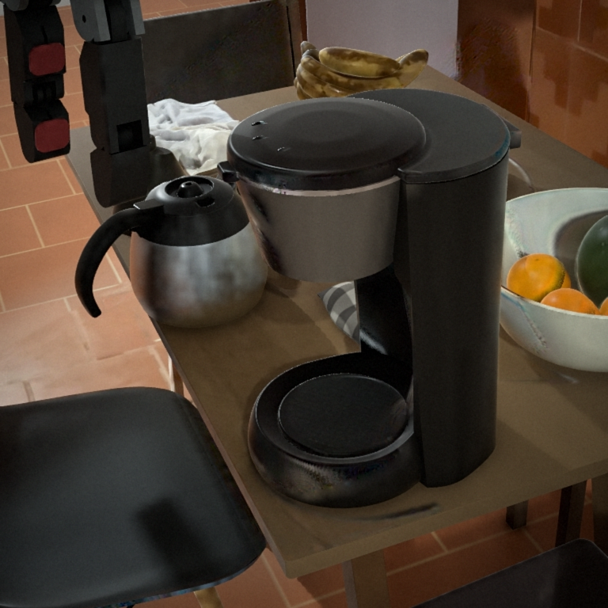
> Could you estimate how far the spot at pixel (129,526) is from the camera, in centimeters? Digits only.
119.3
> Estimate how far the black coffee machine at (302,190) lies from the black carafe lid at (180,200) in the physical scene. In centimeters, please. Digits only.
35.2
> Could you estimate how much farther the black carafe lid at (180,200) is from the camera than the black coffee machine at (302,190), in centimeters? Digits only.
32.9
